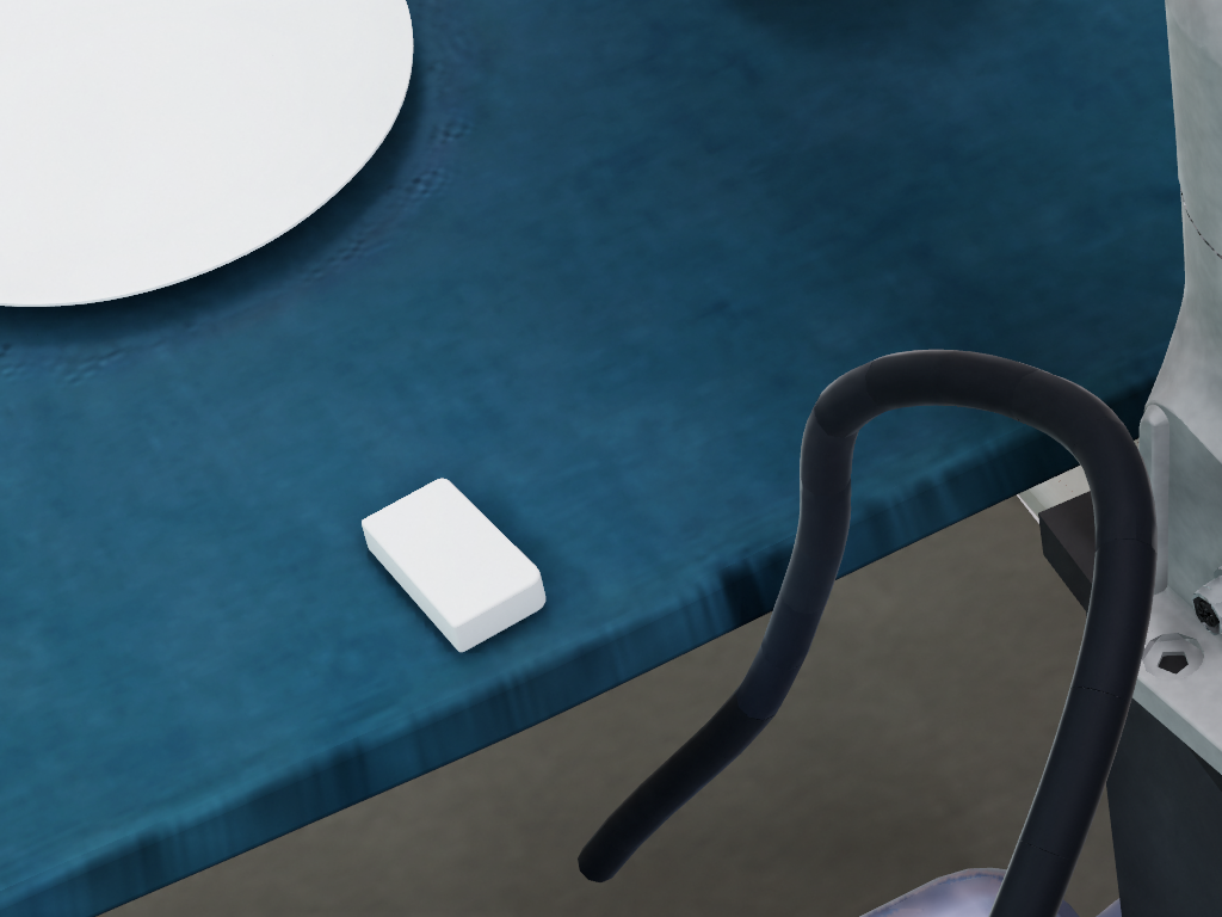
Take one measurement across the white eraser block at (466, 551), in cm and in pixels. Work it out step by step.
Actual span: about 3.2 cm
Opposite edges: (413, 598), (495, 526)
Apparent span = sqrt((495 - 413)^2 + (598 - 526)^2) = 109 px
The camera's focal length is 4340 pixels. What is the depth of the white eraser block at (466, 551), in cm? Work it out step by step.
Distance from the camera = focal length * actual span / apparent span = 4340 * 3.2 / 109 = 127.4 cm
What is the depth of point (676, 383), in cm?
131.6
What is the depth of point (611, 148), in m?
1.40
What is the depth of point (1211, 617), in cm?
114.9
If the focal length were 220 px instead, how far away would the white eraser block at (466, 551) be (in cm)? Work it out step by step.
Distance from the camera = focal length * actual span / apparent span = 220 * 3.2 / 109 = 6.5 cm
